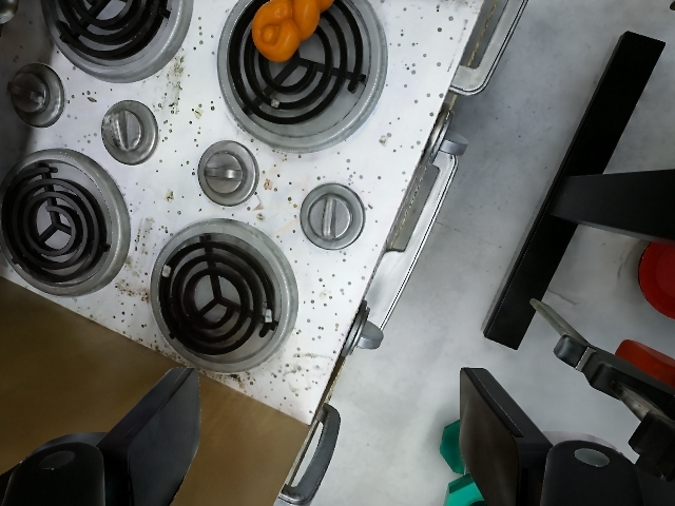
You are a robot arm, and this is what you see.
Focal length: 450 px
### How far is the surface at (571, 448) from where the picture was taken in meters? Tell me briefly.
That's 0.068 meters.

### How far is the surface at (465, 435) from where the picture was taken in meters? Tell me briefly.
That's 0.104 meters.

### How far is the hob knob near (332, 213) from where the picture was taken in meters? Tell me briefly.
That's 0.340 meters.

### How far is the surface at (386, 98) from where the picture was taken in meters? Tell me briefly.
That's 0.340 meters.

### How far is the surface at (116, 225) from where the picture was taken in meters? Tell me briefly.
That's 0.389 meters.

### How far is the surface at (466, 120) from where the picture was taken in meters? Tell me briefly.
That's 0.861 meters.

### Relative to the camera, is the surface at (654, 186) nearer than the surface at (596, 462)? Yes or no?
no

